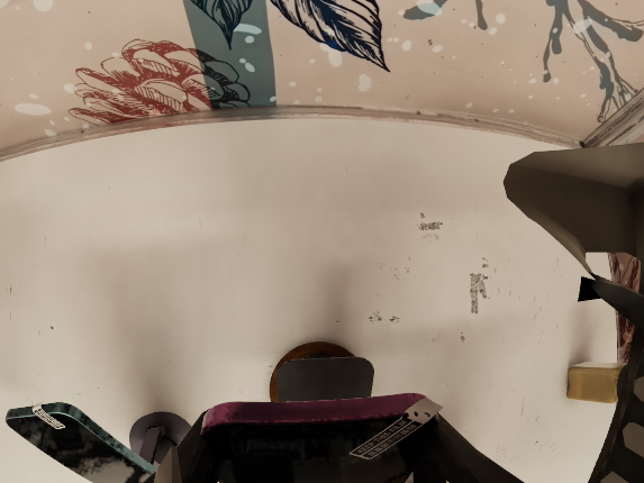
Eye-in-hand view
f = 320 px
Distance (the phone near 355,473, the surface at 591,426): 471 millimeters.
Distance (the surface at 132,37, the surface at 510,301): 526 millimeters.
Distance (the surface at 587,275, the surface at 73,52): 729 millimeters.
Distance (the surface at 201,200, the surface at 468,468): 336 millimeters.
